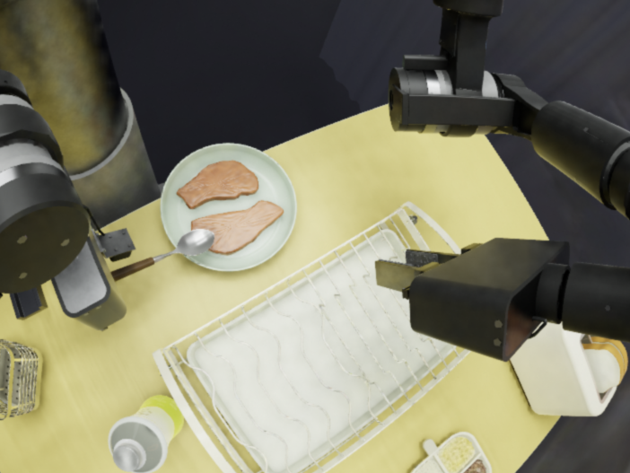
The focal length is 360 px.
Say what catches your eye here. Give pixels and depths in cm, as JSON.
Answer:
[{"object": "brown meat", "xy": [208, 181], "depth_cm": 52.4}, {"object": "spoon", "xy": [205, 238], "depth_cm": 46.6}, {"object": "white dish rack", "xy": [187, 414], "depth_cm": 32.5}, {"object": "wire utensil basket", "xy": [10, 391], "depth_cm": 29.4}]

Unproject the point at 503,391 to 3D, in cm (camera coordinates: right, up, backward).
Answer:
(35.7, -29.5, -56.3)

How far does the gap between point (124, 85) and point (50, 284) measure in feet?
4.177

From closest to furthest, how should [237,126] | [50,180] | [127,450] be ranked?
[50,180], [127,450], [237,126]

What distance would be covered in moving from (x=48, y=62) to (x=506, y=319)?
41.0cm

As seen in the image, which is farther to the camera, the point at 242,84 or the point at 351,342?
the point at 242,84

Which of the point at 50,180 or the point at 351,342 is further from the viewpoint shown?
the point at 351,342

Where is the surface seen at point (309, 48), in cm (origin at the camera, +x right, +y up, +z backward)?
(-3.1, 96.9, -166.4)

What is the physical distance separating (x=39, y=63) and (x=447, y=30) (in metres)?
0.401

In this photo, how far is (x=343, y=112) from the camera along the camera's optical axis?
158.2 cm

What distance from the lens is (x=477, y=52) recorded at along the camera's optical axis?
30.3cm

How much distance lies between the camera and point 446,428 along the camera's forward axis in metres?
0.517

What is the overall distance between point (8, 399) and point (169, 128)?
1.257 meters

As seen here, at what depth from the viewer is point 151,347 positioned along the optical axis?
44.9 centimetres

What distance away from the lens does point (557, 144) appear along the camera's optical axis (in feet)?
0.772

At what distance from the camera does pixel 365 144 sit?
0.641 metres

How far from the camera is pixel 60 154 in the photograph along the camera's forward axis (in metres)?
0.133

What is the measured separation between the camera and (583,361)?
44.1cm
